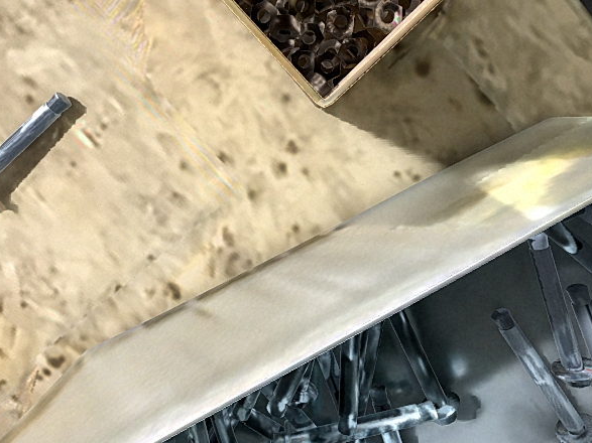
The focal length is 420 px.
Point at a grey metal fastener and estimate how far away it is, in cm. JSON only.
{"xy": [566, 408], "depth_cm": 22.3}
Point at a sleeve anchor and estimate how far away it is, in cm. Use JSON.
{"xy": [313, 440], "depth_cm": 21.3}
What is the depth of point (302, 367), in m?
0.201
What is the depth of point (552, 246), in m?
0.222
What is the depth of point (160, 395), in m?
0.142
